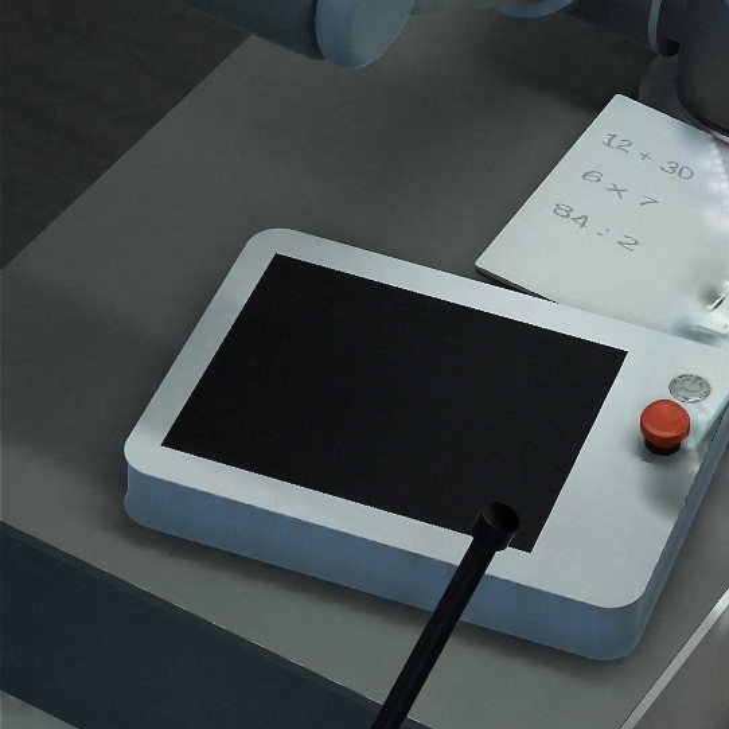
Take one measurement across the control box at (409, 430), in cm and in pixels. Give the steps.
Real span ≈ 32.8 cm
Endpoints: (174, 361), (695, 515)
Span in the image = √((695 − 174)² + (515 − 361)²) = 543 px
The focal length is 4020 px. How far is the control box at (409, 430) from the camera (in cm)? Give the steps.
Distance from the camera = focal length × real span / span in the image = 4020 × 32.8 / 543 = 242.8 cm
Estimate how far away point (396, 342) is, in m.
2.44
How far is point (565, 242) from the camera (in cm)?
253.5
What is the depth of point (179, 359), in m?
2.41
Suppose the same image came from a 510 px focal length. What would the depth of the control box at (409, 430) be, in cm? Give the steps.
Distance from the camera = focal length × real span / span in the image = 510 × 32.8 / 543 = 30.8 cm
